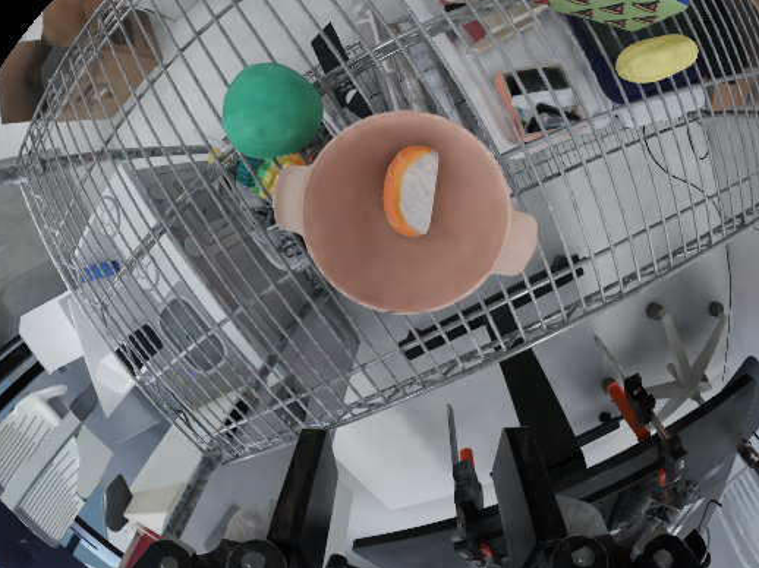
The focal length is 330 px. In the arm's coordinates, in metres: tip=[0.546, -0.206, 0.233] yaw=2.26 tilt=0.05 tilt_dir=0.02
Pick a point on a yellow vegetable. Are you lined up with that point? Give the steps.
Yellow vegetable: pixel (646, 57)
Going straight down, the gripper lands at: (418, 274)
Gap right in the image ≈ 0.159 m
Gap up in the image ≈ 0.179 m
Image right, in the arm's axes = (cos(yaw), sin(yaw)) = (cos(2.26), sin(2.26)) = (-0.636, 0.772)
Image up, in the arm's axes = (-sin(yaw), cos(yaw)) = (-0.772, -0.636)
Move = gap right × image right + gap up × image up = 0.159 × (-0.636, 0.772) + 0.179 × (-0.772, -0.636) = (-0.239, 0.009) m
New position = tip + move = (0.546, -0.206) + (-0.239, 0.009) = (0.307, -0.197) m
Distance to move = √((-0.239)² + 0.009²) = 0.239 m
Lined up (within 0.02 m)? 0.239 ≥ 0.02, so no
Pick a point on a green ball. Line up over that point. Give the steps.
Green ball: pixel (276, 113)
Going straight down, the gripper lands at: (418, 274)
Gap right in the image ≈ -0.078 m
Gap up in the image ≈ 0.112 m
Image right, in the arm's axes = (cos(yaw), sin(yaw)) = (cos(2.26), sin(2.26)) = (-0.636, 0.772)
Image up, in the arm's axes = (-sin(yaw), cos(yaw)) = (-0.772, -0.636)
Move = gap right × image right + gap up × image up = -0.078 × (-0.636, 0.772) + 0.112 × (-0.772, -0.636) = (-0.037, -0.131) m
New position = tip + move = (0.546, -0.206) + (-0.037, -0.131) = (0.509, -0.337) m
Distance to move = √((-0.037)² + (-0.131)²) = 0.136 m
Lined up before the move (within 0.02 m)? 0.136 ≥ 0.02, so no
